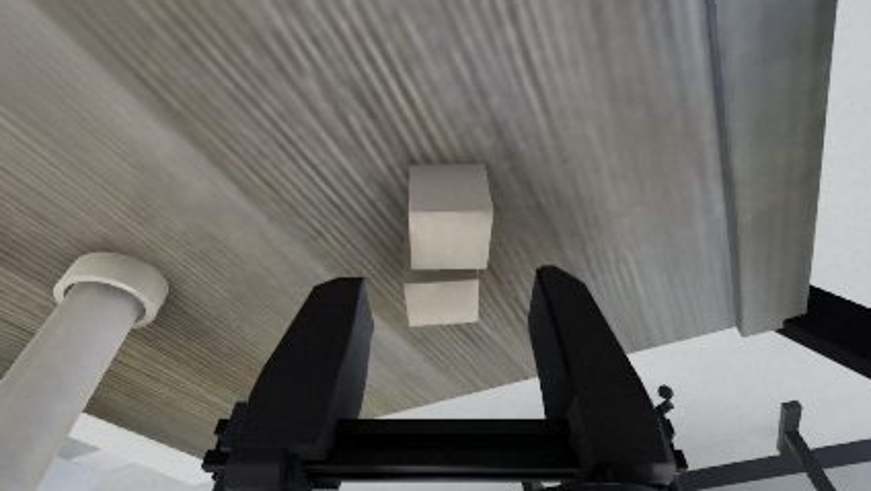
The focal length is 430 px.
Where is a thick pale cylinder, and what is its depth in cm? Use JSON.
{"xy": [7, 459], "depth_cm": 13.7}
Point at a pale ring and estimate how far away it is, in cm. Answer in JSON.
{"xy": [153, 286], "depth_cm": 19.6}
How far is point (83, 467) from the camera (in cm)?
46.0
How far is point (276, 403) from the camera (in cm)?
8.9
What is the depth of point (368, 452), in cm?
8.9
